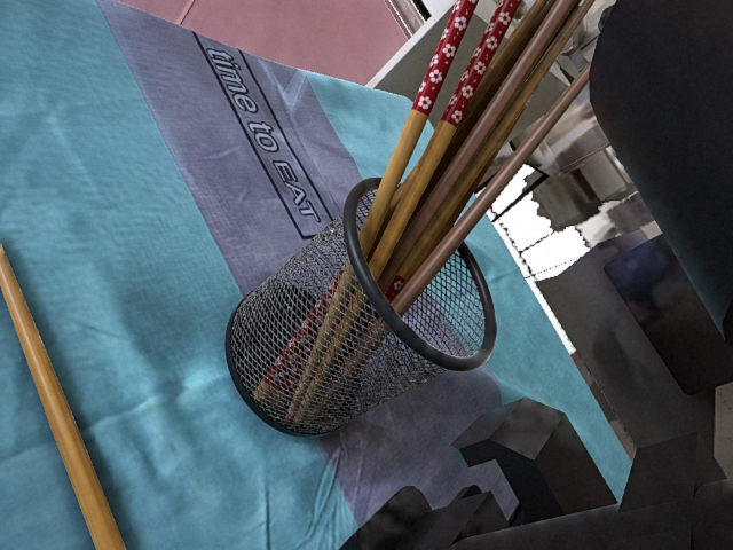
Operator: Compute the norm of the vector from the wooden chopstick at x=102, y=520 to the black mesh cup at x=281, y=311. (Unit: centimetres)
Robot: 13.1
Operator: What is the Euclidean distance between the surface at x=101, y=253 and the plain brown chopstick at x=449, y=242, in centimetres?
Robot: 15.6
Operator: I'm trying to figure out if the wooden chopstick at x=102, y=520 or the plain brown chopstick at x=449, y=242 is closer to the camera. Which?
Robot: wooden chopstick
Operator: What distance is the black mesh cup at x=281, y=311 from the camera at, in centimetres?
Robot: 26.9
